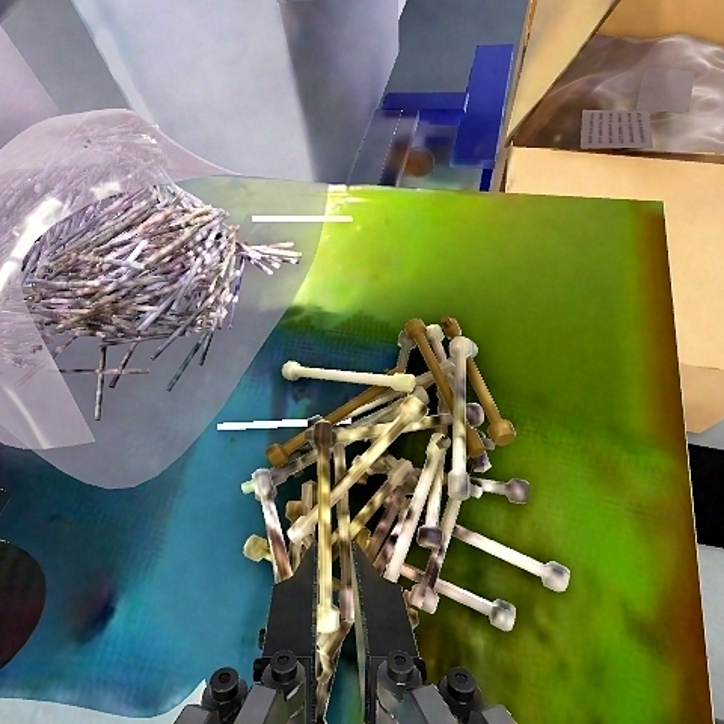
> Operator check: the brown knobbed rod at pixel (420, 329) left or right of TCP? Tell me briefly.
Hmm, right.
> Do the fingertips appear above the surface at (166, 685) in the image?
Yes.
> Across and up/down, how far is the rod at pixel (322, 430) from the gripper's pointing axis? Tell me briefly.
Go 0.5 centimetres to the left and 3.5 centimetres up.
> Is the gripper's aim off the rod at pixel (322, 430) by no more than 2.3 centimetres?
no
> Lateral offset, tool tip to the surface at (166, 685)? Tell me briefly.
It comes to 7.5 centimetres to the left.
